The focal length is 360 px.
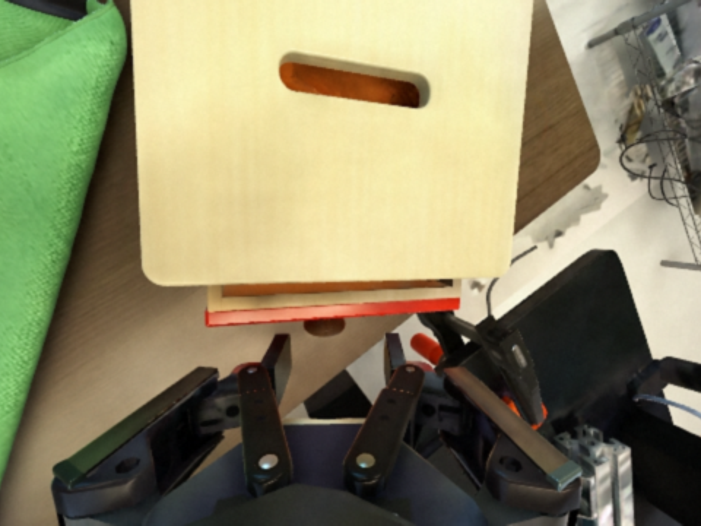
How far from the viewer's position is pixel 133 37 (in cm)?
10.9

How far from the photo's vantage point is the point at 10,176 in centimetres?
18.7

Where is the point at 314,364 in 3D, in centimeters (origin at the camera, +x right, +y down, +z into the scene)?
(-2.5, 7.2, 25.7)

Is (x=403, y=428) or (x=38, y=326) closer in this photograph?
(x=403, y=428)

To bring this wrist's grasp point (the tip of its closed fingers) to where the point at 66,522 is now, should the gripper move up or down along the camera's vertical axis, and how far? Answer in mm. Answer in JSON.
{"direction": "down", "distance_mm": 20}

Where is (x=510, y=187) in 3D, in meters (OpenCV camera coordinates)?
(0.070, -0.033, 0.156)

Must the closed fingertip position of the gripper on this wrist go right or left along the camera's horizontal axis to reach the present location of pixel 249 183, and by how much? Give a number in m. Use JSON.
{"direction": "left", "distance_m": 0.028}

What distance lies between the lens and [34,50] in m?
0.178

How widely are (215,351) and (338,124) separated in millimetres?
171

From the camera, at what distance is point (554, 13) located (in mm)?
1108

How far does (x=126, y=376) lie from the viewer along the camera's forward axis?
0.221 metres

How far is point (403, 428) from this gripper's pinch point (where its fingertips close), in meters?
0.090

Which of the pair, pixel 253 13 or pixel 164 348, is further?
pixel 164 348

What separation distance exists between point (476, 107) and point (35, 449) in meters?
0.297

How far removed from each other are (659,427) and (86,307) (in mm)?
474

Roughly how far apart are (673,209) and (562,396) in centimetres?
156.3

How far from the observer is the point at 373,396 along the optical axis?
1.092m

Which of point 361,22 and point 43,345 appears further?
point 43,345

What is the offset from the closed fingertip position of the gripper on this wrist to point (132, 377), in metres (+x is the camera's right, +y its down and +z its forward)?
(-0.126, 0.024, 0.026)

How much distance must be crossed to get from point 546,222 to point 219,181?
1.306m

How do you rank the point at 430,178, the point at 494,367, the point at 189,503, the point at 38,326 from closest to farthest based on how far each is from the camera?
the point at 189,503
the point at 430,178
the point at 38,326
the point at 494,367

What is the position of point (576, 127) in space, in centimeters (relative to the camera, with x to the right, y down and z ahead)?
(19.2, -11.5, 30.1)

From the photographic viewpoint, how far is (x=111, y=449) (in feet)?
0.333

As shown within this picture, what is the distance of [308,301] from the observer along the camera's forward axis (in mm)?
149

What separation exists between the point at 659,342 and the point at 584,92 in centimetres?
107.6

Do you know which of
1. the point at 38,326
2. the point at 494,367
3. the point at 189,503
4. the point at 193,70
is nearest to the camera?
the point at 189,503

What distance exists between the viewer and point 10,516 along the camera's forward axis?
212 mm
